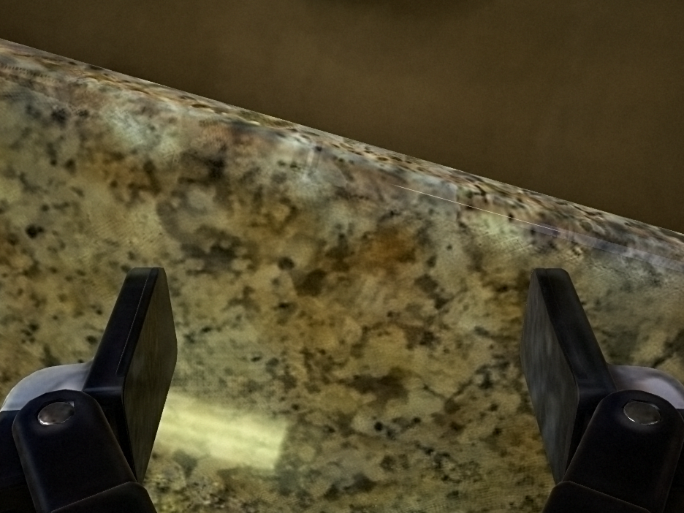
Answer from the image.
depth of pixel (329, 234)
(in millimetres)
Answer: 260 mm
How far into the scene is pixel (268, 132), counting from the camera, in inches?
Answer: 10.1 in
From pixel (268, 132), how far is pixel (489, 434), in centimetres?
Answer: 13.2 cm
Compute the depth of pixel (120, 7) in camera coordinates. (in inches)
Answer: 14.4 in
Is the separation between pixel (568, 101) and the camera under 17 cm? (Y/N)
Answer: N
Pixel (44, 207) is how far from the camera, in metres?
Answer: 0.260 m
